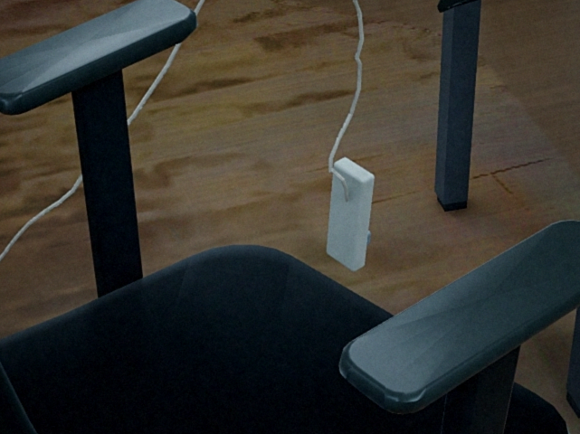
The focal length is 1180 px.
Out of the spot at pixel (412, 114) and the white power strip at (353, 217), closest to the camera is the white power strip at (353, 217).
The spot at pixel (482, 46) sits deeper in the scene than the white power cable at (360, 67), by 1.13m.
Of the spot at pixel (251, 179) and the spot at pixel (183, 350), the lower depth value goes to the spot at pixel (183, 350).
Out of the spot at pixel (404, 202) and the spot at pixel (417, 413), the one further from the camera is the spot at pixel (404, 202).
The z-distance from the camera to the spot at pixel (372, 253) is 2.28m.
